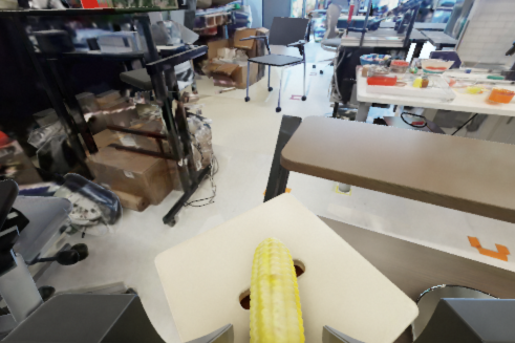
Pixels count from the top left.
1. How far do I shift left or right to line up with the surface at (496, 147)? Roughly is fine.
Something like 0.28 m right.
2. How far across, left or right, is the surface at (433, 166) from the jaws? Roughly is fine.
It comes to 0.18 m right.
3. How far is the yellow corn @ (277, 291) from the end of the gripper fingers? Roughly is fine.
Close to 0.02 m.
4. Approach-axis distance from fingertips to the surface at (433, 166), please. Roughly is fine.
Close to 0.16 m.
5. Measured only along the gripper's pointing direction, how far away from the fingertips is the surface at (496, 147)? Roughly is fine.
0.21 m more.
